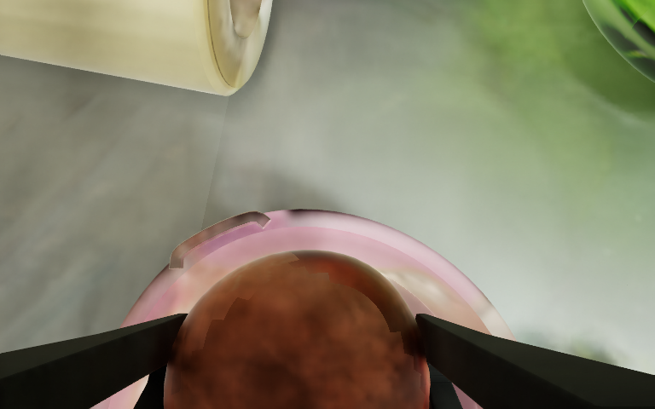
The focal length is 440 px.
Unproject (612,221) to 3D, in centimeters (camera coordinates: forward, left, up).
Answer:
(25.1, -16.2, -1.0)

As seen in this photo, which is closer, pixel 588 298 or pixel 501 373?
pixel 501 373

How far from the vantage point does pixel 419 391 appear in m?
0.098

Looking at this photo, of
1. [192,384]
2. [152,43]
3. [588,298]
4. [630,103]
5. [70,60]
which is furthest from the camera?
[630,103]

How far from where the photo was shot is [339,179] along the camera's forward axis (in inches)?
10.11

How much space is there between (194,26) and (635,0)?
0.180 metres

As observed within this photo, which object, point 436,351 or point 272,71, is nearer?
point 436,351

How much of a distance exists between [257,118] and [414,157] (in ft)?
0.316

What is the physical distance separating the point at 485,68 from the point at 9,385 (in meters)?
0.279

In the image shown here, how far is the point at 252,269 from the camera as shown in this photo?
0.106 m

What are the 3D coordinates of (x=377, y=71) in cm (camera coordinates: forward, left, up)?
(27.3, -3.1, 8.2)

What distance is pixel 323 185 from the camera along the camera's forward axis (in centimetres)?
25.6

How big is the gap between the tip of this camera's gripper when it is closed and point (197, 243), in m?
0.058

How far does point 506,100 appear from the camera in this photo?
10.56 inches

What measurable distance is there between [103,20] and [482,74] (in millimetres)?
208

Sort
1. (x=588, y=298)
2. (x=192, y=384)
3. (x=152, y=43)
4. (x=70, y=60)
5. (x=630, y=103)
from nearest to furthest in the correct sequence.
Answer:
(x=192, y=384)
(x=152, y=43)
(x=70, y=60)
(x=588, y=298)
(x=630, y=103)

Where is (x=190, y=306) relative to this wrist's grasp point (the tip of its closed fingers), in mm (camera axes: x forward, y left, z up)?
(55, 47, -5)

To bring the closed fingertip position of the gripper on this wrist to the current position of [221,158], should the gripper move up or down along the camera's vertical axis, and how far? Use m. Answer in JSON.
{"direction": "up", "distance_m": 0.062}

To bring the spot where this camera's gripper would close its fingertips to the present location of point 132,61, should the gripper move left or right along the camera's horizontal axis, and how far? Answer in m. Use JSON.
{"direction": "left", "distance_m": 0.082}

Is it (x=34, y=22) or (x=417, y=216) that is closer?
(x=34, y=22)

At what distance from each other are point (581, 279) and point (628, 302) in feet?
0.088

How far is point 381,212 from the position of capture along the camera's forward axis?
9.92 inches

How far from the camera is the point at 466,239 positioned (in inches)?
9.78

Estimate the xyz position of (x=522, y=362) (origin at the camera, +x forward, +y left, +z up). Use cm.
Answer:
(6.2, -2.7, -2.2)

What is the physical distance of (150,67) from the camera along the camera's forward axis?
0.669 feet

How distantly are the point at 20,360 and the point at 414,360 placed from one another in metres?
0.074

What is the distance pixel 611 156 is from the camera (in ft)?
0.852
